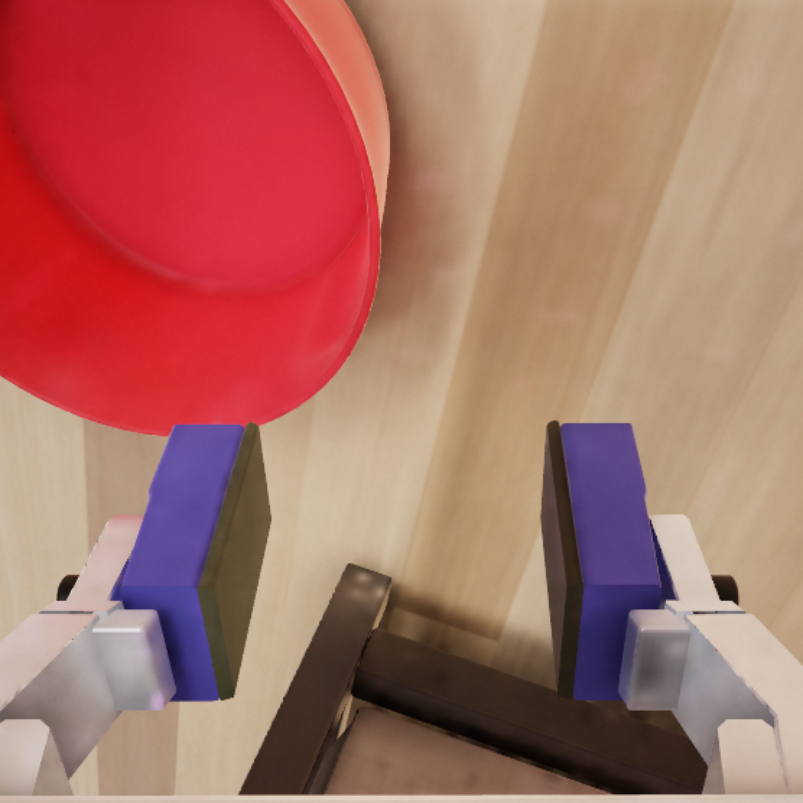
Query: Estimate depth: point (543, 338). Use mm. Number only.
Result: 249
Query: Moving forward 50 mm along where it's aimed, does the hand stay short of point (335, 478)? (Y/N)
Result: Y
Query: Relative to where the hand is now, is point (543, 338) left or right?
Result: right
